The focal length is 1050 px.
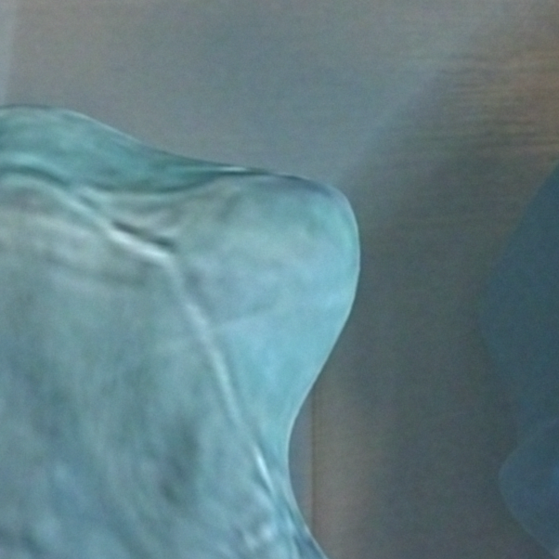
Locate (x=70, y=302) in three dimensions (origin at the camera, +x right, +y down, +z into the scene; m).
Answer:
(-0.022, 0.002, 0.112)

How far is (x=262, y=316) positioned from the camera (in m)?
0.109

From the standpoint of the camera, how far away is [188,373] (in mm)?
108

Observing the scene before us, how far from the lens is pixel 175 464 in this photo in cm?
10.7

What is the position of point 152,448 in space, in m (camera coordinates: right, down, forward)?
(-0.013, 0.017, 0.108)

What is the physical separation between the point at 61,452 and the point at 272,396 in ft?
0.074

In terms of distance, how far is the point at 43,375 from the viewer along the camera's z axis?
0.369 feet

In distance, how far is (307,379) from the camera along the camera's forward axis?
0.113 m

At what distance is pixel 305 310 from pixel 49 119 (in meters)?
0.040

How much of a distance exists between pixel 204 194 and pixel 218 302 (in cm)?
1.2

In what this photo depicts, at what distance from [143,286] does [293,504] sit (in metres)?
0.030

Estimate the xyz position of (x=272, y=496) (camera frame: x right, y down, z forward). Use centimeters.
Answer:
(-0.1, 2.3, 11.1)

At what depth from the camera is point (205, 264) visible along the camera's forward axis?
0.108m

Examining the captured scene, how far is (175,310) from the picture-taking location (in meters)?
0.109

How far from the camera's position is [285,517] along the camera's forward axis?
4.42 inches

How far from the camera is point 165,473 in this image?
107 millimetres

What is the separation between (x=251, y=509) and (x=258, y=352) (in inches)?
0.62
